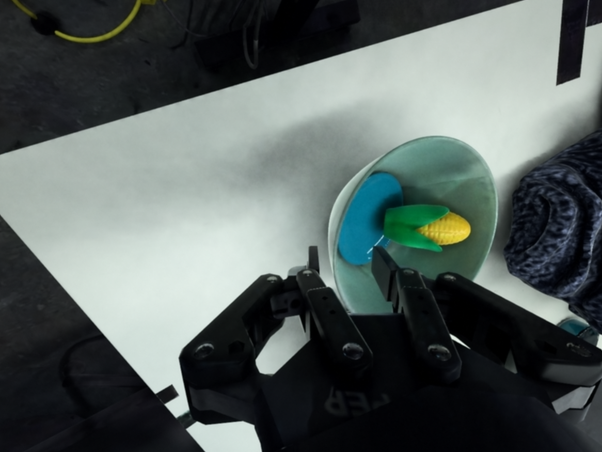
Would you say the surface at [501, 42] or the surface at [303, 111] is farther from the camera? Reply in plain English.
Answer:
The surface at [501, 42] is further.
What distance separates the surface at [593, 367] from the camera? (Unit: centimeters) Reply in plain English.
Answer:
It's roughly 7.0 centimeters from the lens.
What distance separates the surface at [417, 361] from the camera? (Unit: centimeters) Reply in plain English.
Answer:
Close to 7.1 centimeters.
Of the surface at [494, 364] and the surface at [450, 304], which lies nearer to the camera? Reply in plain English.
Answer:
The surface at [494, 364] is nearer the lens.
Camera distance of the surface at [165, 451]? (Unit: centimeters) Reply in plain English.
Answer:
Depth: 62.9 centimeters.
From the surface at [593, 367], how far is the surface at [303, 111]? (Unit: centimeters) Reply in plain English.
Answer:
It comes to 22.9 centimeters.
